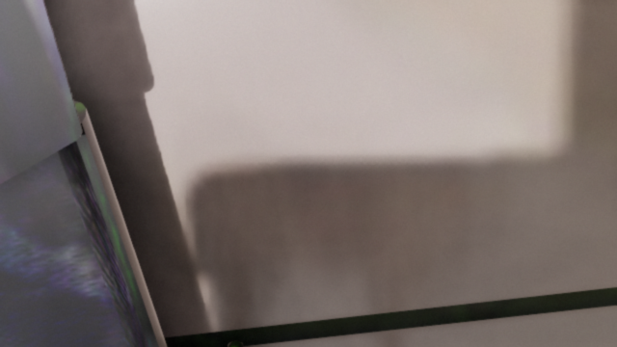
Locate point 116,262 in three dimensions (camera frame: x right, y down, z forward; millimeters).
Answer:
(-30, 14, 111)

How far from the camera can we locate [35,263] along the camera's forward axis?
11.1 cm

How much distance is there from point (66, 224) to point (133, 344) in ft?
0.08

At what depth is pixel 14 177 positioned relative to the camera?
105mm

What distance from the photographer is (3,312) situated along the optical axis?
115 mm

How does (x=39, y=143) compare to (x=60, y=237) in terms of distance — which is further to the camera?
(x=60, y=237)

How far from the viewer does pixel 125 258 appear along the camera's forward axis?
0.10 metres

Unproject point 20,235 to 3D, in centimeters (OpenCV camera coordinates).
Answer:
(-4.4, 0.9, 10.9)

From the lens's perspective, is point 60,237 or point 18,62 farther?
point 60,237

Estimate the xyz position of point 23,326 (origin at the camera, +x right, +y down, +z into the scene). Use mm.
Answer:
(-46, 25, 116)

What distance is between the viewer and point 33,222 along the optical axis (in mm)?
108

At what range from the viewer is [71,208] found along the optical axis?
10.8cm

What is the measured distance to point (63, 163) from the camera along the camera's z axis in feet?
0.34

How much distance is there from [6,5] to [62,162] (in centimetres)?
3.0

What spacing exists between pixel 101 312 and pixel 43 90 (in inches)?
1.77

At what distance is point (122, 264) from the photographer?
0.10 m

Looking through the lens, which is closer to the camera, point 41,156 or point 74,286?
point 41,156

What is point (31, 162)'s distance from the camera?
0.288 feet
